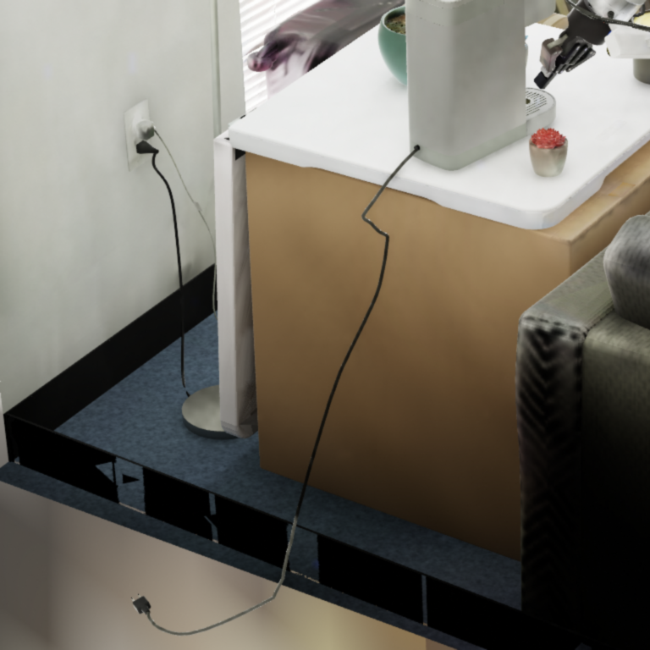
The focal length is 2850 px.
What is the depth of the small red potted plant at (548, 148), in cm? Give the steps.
True size ≈ 7.7 cm
Endpoints: (548, 128), (548, 177)
Size in the image = 177 - 128 = 49 px
Distance = focal length * true size / size in the image = 2850 * 7.7 / 49 = 447.9 cm
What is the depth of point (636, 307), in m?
4.170
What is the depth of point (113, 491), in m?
4.927
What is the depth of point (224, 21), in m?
5.272
